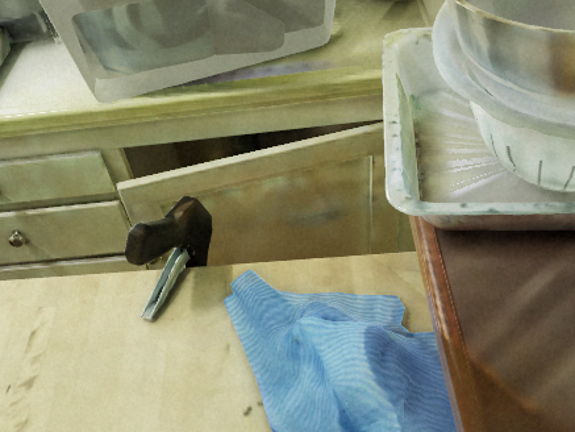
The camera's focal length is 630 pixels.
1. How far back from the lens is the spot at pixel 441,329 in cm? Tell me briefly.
Approximately 50.4 centimeters.
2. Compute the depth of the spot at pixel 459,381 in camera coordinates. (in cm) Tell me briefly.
The camera is 46.9 centimeters from the spot at pixel 459,381.
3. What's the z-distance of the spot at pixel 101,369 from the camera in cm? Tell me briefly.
That's 67.9 centimeters.
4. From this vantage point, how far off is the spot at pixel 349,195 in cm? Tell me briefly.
The depth is 119.9 centimeters.
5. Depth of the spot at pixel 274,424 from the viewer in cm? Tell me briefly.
It's about 61.6 centimeters away.
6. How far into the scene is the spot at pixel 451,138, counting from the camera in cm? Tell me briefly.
Approximately 63.7 centimeters.
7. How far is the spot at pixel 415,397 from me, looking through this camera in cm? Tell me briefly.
Around 59.6 centimeters.
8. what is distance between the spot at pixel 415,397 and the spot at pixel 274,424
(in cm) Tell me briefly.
About 13.8 centimeters.
